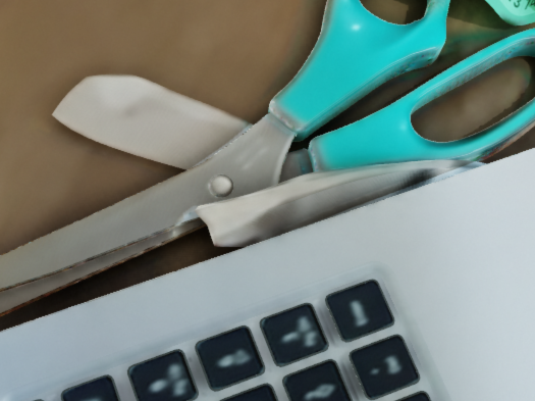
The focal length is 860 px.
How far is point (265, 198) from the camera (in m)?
0.23
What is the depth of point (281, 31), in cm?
27.2
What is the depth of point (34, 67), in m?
0.26
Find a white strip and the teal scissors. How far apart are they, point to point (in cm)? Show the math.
White strip: at (136, 104), depth ≈ 25.8 cm
Teal scissors: at (90, 249), depth ≈ 23.7 cm
Gap in the image plane ≈ 4.5 cm
Depth gap = 25.8 − 23.7 = 2.1 cm
Straight-line distance = √(gap in the image plane² + depth gap²) = √(4.5² + 2.1²) = 5.0 cm
